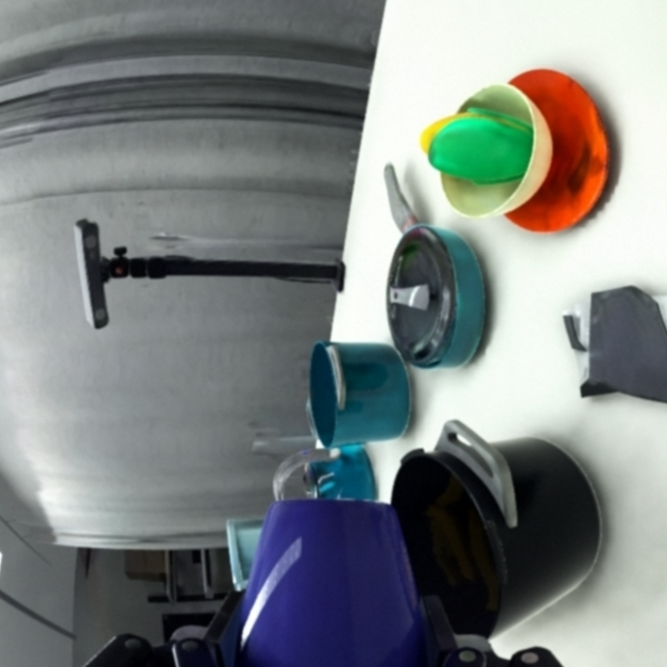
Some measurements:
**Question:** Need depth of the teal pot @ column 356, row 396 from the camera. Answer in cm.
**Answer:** 34 cm, roughly.

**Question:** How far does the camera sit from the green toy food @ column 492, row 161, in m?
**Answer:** Looks like 0.17 m.

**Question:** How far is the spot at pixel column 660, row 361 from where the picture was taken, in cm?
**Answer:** About 11 cm from the camera.

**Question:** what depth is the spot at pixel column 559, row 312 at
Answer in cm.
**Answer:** About 18 cm.

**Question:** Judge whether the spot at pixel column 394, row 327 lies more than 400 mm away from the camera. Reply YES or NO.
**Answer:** NO

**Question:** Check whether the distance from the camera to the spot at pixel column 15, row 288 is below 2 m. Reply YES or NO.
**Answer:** YES

